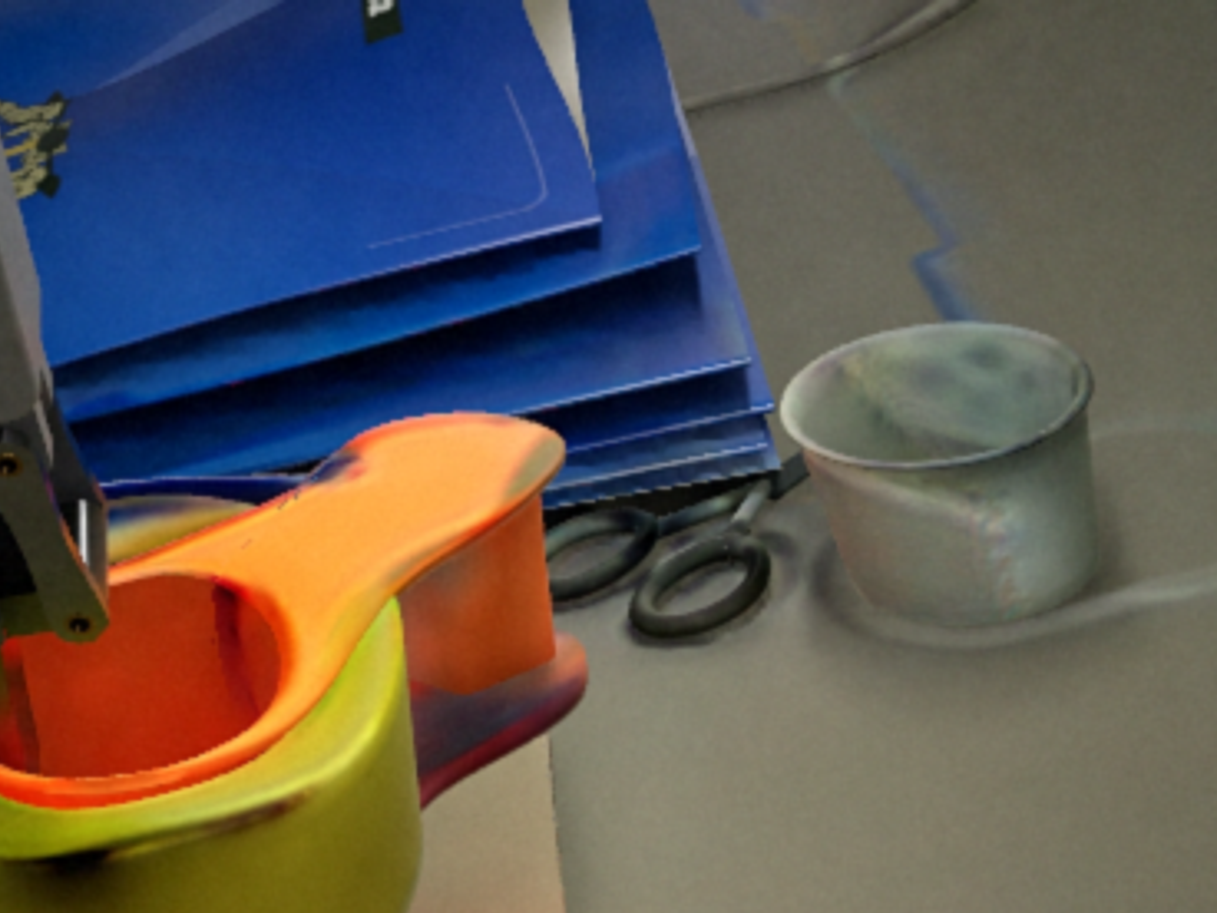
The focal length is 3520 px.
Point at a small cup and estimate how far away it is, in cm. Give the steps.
Pixel: (1003, 468)
Edges: (814, 480), (1094, 467)
Span in the image = √((1094 - 814)² + (480 - 467)²) = 280 px
Real span ≈ 7.2 cm
Distance = focal length · real span / span in the image = 3520 · 7.2 / 280 = 90.5 cm
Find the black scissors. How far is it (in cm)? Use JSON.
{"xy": [795, 471], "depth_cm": 99.1}
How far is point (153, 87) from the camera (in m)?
1.095
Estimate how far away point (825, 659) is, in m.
0.915
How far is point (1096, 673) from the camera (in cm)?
89.0
